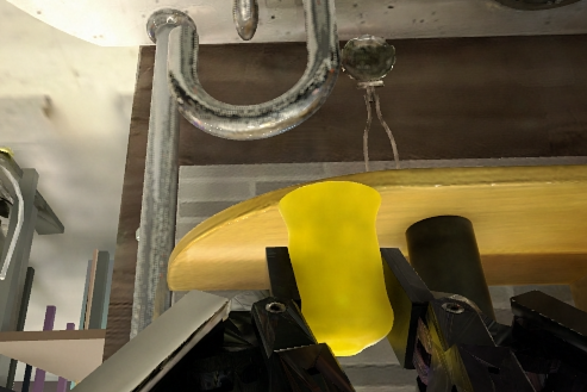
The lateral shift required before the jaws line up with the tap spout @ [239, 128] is thirty millimetres to the left.
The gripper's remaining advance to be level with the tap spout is one hundred ten millimetres.
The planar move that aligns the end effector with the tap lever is twenty-four millimetres to the left and seventy-five millimetres up.
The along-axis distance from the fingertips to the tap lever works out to two hundred nineteen millimetres.
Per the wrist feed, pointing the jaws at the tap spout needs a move up.
